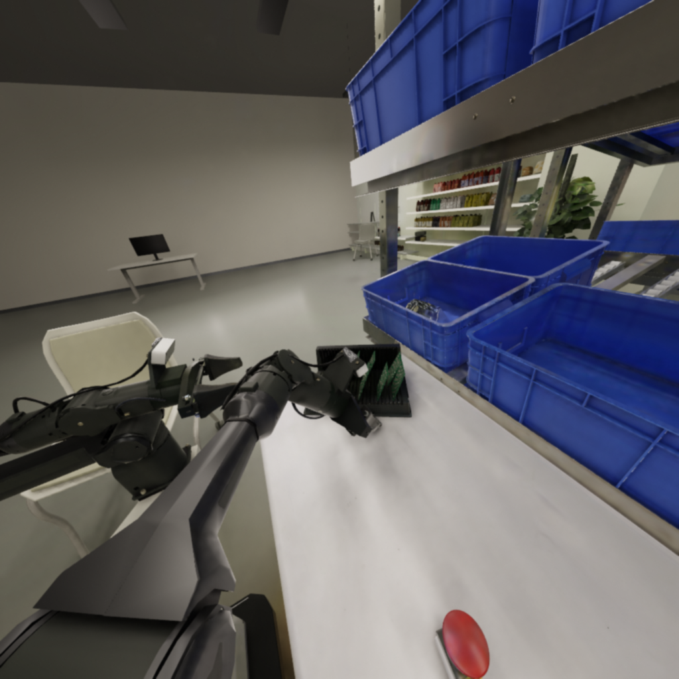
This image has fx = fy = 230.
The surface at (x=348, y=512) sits 0.380 m from the camera.
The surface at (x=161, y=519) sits 0.137 m from the camera.
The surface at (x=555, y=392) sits 0.363 m from the camera.
